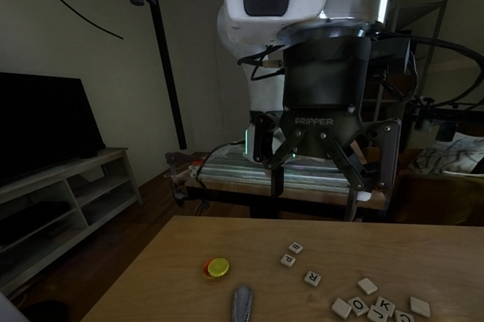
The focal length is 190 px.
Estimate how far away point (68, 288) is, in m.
1.151
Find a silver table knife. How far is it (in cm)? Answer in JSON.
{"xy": [243, 308], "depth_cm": 25.0}
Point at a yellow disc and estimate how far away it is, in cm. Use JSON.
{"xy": [216, 270], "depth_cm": 29.8}
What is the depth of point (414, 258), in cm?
32.2
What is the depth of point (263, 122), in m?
0.222
